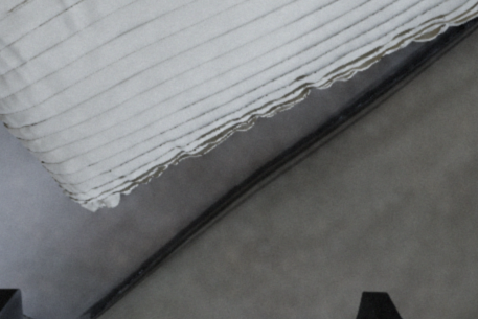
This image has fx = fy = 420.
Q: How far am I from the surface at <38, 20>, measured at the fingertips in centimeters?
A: About 17.1 centimeters.
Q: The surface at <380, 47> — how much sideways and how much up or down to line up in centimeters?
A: 12.3 centimeters to the right, 7.0 centimeters up.
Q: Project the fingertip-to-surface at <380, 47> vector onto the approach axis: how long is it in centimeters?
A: About 19.1 centimeters.
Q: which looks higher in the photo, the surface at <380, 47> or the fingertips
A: The surface at <380, 47>.
